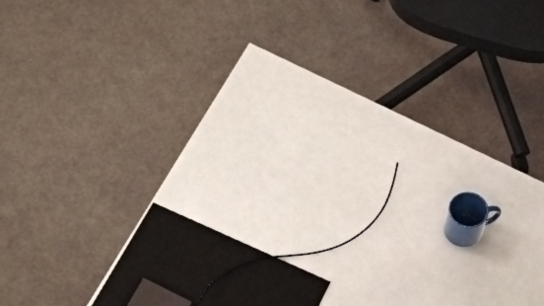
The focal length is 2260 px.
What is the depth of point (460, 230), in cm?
450.4
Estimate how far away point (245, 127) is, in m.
4.672
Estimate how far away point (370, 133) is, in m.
4.675
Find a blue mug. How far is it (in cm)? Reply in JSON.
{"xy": [465, 208], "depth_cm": 457.8}
